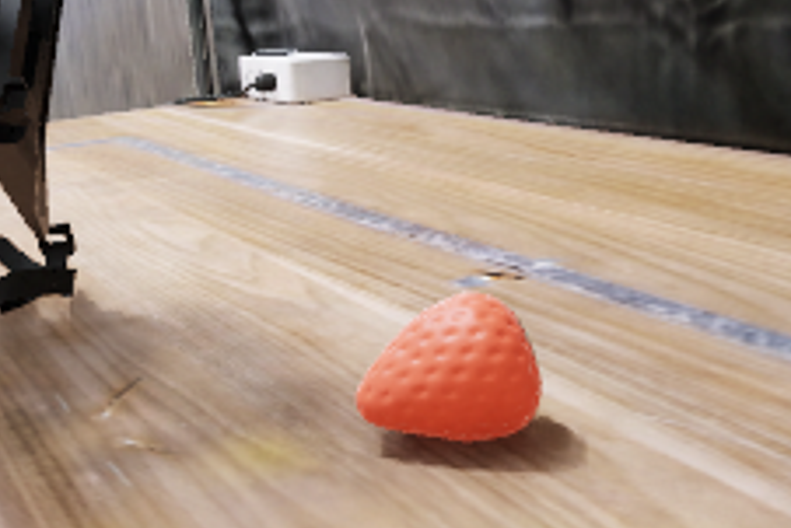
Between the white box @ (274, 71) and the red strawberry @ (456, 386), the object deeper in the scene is the white box.
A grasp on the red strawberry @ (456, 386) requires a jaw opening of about 4.6 cm.
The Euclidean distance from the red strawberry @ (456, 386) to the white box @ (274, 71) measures 92.2 cm.
